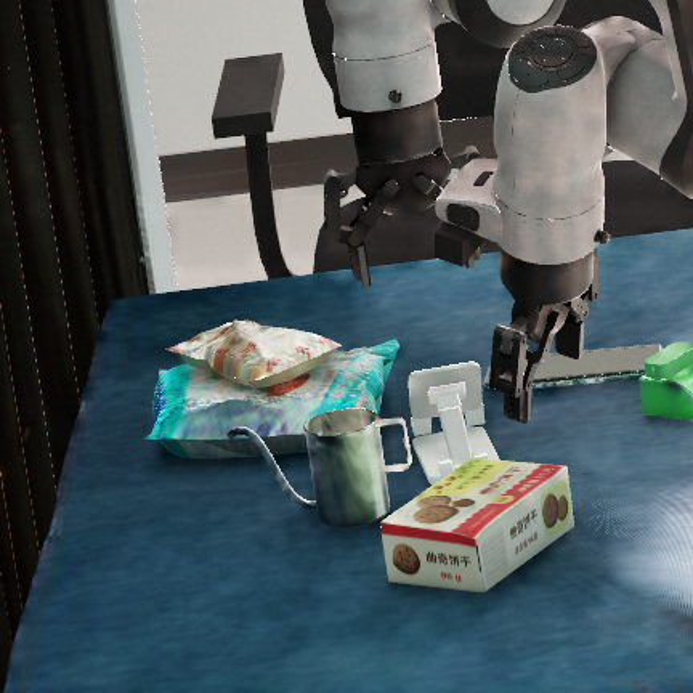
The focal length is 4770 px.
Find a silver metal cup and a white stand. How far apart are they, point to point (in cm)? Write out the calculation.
Silver metal cup: at (344, 477), depth ≈ 406.8 cm
White stand: at (462, 379), depth ≈ 420.1 cm
Offset across the image ≈ 12.7 cm
Depth offset = 420.1 - 406.8 = 13.3 cm
Distance = √(offset across the image² + depth offset²) = √(12.7² + 13.3²) = 18.4 cm
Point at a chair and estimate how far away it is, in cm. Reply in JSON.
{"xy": [249, 77], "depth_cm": 573.5}
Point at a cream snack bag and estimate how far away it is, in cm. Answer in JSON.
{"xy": [267, 352], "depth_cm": 426.7}
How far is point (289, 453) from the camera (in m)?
4.278
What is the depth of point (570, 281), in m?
3.783
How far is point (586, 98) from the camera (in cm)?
367.1
